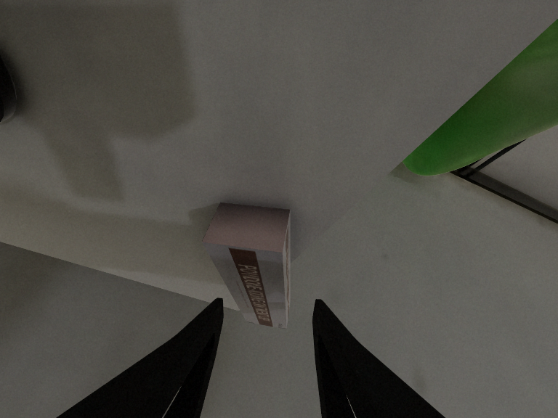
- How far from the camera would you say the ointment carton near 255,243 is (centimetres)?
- 7.9 cm
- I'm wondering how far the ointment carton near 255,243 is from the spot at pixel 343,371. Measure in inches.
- 1.9 in
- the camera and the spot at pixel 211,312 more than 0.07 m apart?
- yes
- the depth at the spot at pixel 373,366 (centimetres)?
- 6.0 cm
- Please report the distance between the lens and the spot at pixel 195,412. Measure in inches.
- 3.1 in
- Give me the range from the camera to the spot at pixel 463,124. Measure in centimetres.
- 52.0 cm
